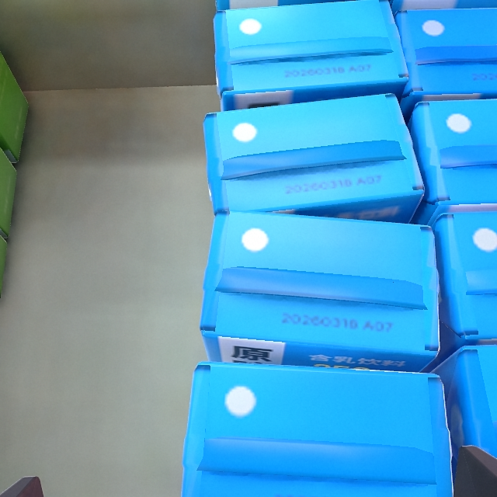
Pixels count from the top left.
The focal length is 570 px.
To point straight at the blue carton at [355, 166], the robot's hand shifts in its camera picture up.
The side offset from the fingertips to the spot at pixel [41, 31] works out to 3.9 inches to the left.
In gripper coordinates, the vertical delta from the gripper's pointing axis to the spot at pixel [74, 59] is 2.5 inches up.
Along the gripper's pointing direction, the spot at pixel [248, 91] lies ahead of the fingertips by 4.3 inches.
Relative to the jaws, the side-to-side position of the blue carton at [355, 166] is 1.4 inches to the right.
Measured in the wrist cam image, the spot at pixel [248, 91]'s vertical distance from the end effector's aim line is 2.4 inches up.
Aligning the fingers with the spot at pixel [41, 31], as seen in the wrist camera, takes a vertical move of 3.0 inches up.
